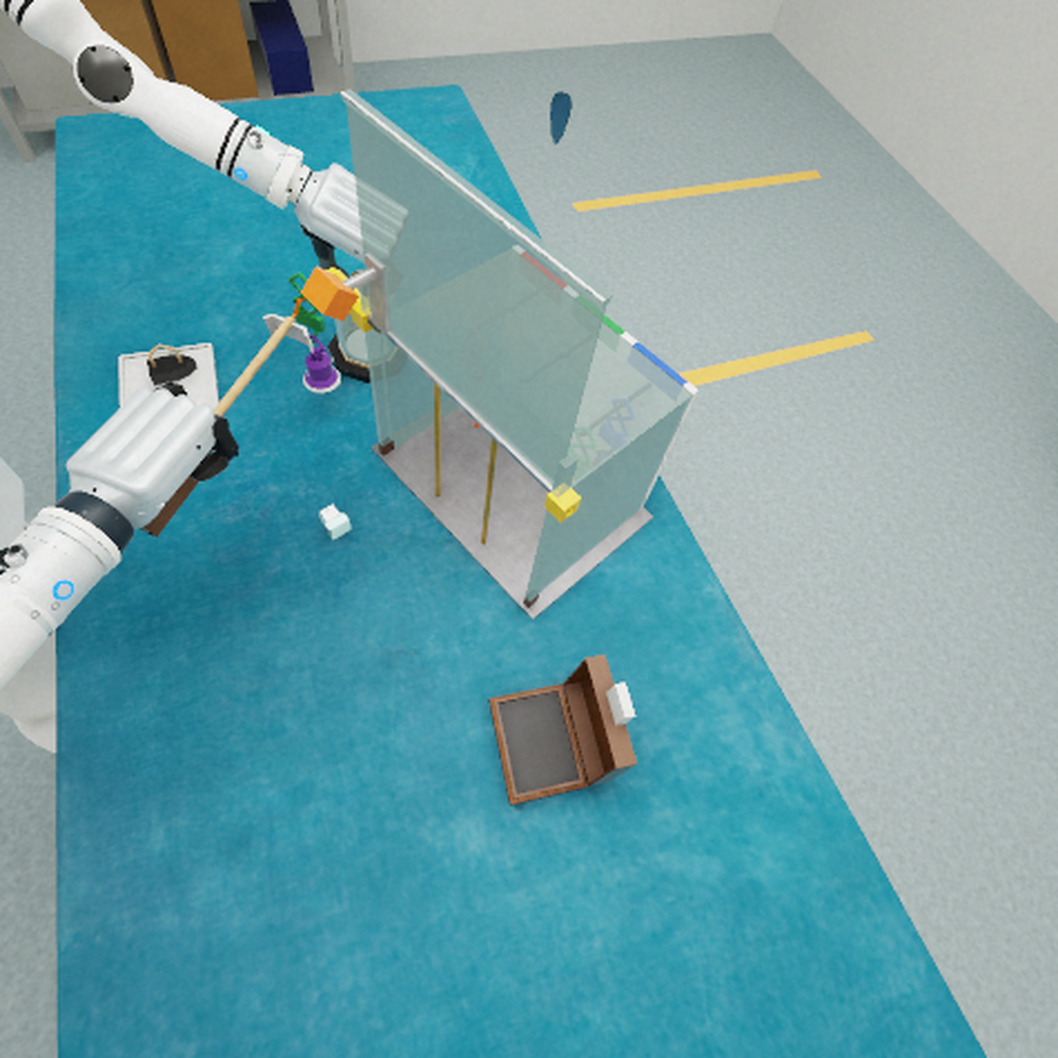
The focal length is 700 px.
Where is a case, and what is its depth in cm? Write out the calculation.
Location: (537, 774)
Endpoints: (553, 686), (579, 788)
Size in pixels = sqrt((579 - 553)^2 + (788 - 686)^2) = 105 px
True size ≈ 9.7 cm
Depth = focal length * true size / size in pixels = 700 * 9.7 / 105 = 64.7 cm
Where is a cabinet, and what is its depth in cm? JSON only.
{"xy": [553, 368], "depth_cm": 47.9}
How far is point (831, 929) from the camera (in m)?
0.629
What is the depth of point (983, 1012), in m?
1.219
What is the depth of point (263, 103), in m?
1.221
